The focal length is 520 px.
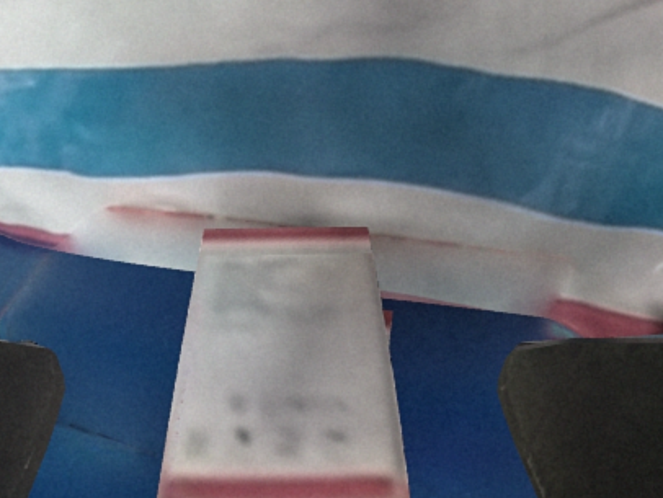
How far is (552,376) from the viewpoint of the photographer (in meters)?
0.079

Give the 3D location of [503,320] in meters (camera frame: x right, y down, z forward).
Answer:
(0.108, 0.044, 0.312)

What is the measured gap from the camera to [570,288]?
29.9cm

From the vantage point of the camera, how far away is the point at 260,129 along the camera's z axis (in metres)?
0.255

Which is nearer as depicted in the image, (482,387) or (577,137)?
(577,137)

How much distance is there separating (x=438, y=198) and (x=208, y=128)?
0.126 meters

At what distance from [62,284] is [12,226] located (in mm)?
72

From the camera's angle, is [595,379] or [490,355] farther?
[490,355]

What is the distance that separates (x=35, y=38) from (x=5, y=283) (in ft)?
0.556

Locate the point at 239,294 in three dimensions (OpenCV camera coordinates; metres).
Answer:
(-0.033, 0.017, 0.185)

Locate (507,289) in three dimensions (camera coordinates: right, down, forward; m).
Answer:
(0.108, 0.025, 0.306)

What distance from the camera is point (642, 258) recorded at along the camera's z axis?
0.909 feet

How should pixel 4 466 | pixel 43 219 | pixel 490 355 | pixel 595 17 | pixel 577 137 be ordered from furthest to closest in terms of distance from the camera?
1. pixel 43 219
2. pixel 490 355
3. pixel 577 137
4. pixel 595 17
5. pixel 4 466

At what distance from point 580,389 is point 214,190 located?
243 millimetres

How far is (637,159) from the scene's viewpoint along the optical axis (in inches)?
9.40

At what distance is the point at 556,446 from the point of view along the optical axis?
7.6cm

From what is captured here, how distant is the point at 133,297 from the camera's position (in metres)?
0.305

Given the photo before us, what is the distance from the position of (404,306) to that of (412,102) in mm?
131

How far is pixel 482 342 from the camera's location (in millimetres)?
297

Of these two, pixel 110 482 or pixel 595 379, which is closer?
pixel 595 379

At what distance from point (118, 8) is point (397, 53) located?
13.3 cm

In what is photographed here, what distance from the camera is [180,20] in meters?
0.218

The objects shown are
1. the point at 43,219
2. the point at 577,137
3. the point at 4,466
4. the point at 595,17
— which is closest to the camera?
the point at 4,466
